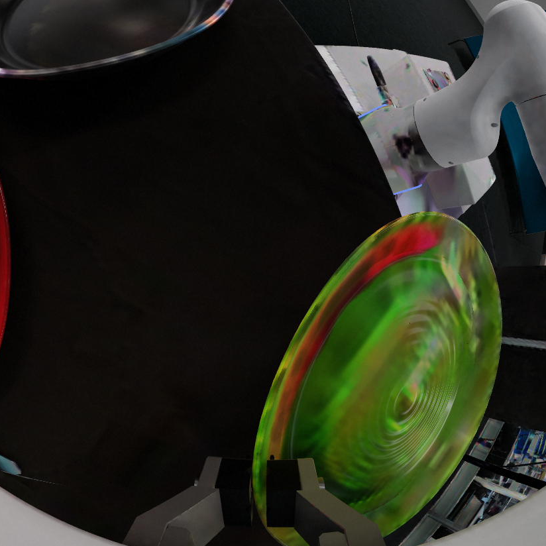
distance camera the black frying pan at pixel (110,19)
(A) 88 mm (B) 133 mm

B

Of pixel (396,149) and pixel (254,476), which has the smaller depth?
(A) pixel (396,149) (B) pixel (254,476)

B

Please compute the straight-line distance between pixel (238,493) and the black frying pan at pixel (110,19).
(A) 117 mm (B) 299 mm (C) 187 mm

B

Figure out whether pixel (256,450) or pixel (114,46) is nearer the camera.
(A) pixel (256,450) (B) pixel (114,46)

A

